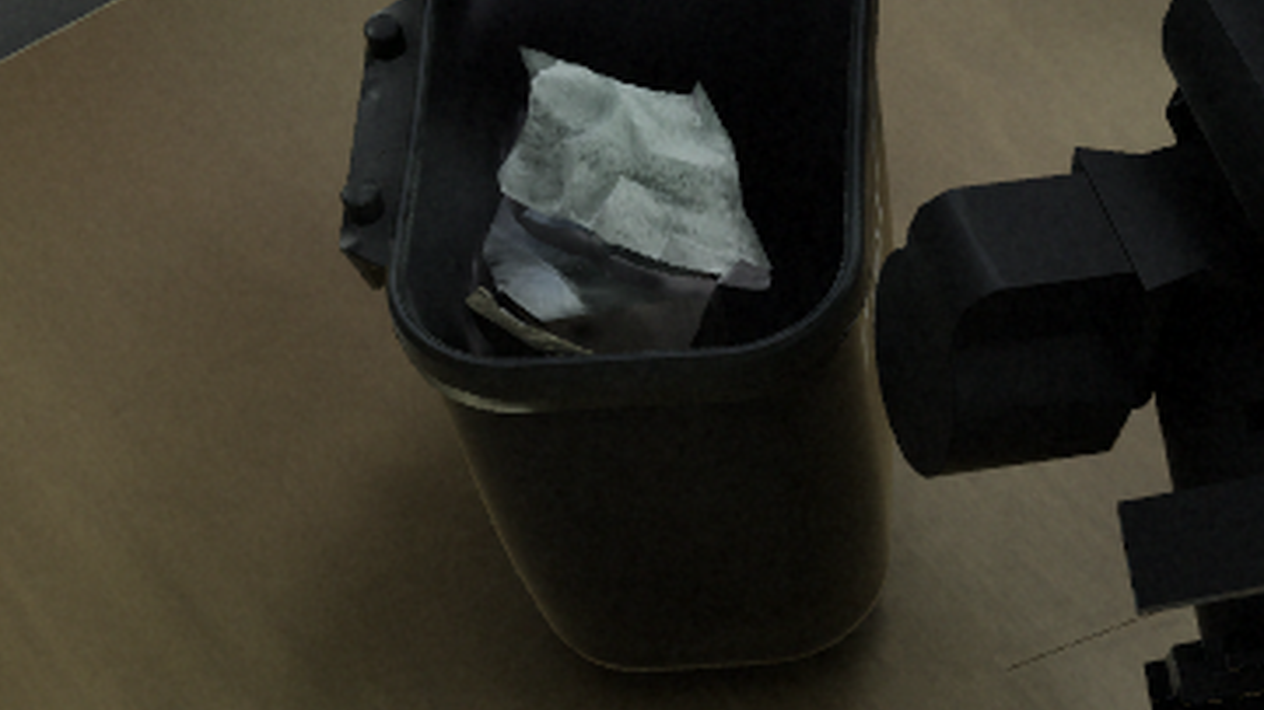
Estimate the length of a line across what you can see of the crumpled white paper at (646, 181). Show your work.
True size: about 6.6 cm
Endpoints: (507, 154), (741, 200)
Size in the image = sqrt((741 - 507)^2 + (200 - 154)^2) = 238 px
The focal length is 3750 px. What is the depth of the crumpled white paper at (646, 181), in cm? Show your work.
Distance = focal length * true size / size in the image = 3750 * 6.6 / 238 = 104.0 cm
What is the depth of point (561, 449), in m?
1.00
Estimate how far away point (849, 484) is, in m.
1.04
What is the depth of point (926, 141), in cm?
121.9
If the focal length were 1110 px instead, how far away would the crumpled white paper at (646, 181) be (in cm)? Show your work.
Distance = focal length * true size / size in the image = 1110 * 6.6 / 238 = 30.8 cm
